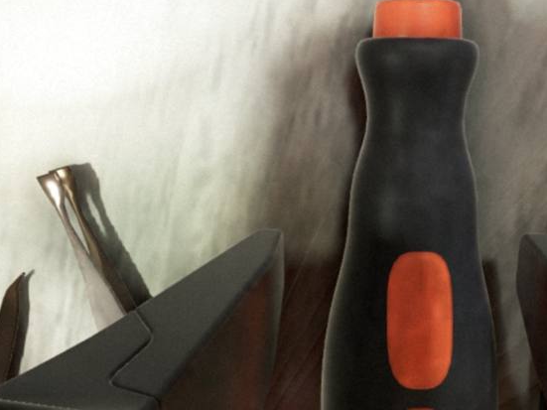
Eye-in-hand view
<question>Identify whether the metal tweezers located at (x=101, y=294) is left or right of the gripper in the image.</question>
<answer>left</answer>
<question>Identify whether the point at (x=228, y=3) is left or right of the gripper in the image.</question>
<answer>left</answer>
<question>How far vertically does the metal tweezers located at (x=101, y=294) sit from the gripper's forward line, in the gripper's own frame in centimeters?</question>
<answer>down: 1.2</answer>
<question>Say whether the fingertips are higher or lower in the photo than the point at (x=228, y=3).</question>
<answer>lower</answer>
